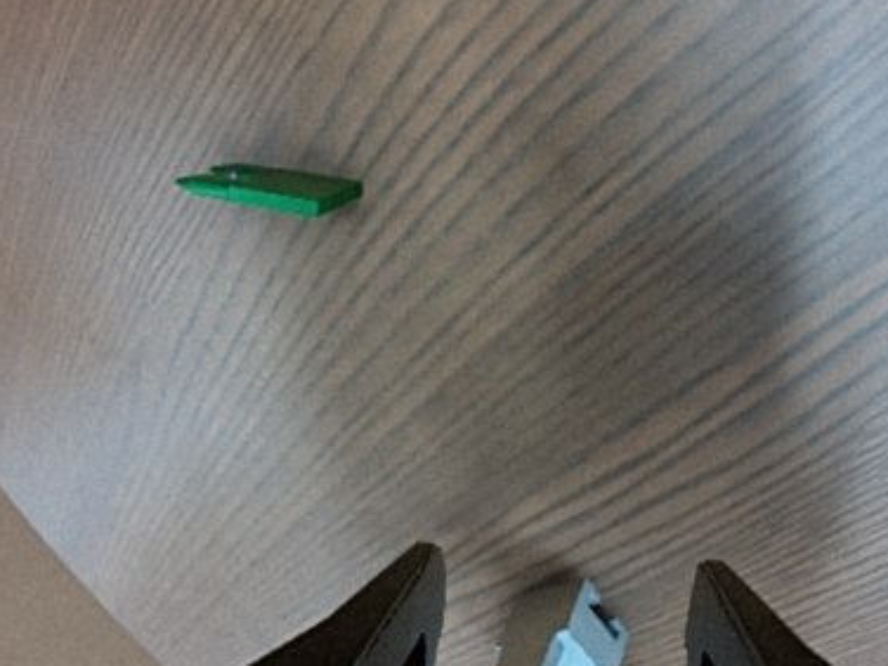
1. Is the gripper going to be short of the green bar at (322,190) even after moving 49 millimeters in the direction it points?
yep
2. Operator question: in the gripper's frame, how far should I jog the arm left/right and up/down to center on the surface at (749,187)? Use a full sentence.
The sideways and vertical offset from the gripper's axis to the surface at (749,187) is 3.6 centimeters right and 4.3 centimeters up.
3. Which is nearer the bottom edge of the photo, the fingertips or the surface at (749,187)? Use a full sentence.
The fingertips are nearer the bottom of the photo than the surface at (749,187).
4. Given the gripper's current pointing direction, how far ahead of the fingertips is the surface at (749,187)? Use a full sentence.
Measured along the approach axis, the fingertips are short of the surface at (749,187) by 7.0 centimeters.
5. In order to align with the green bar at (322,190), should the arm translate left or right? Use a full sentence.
Relative to my fingers, the green bar at (322,190) is on my left.
